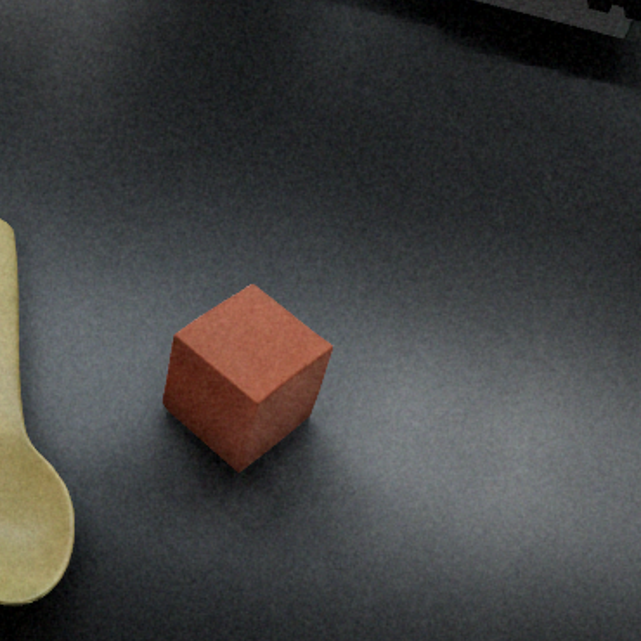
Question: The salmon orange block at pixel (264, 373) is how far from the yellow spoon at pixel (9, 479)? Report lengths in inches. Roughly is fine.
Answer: 3

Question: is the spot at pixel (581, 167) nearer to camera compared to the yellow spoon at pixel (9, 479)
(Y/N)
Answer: N

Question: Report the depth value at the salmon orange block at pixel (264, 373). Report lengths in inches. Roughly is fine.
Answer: 13

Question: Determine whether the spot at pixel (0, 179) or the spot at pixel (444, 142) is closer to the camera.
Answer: spot at pixel (0, 179)

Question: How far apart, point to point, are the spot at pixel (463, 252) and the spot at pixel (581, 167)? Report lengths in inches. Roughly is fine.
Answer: 4

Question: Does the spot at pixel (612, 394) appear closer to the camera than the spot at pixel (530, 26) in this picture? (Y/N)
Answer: Y

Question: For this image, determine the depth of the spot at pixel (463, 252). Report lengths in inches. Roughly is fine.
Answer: 17

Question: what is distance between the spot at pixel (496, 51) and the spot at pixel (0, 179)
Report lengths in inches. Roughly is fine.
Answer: 10

